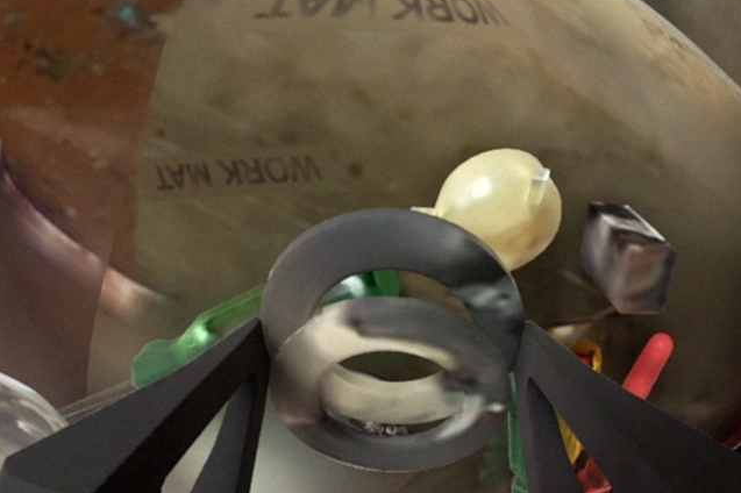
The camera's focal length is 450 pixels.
What's the straight-line gap from fingertip to the small rectangular block?

About 0.076 m

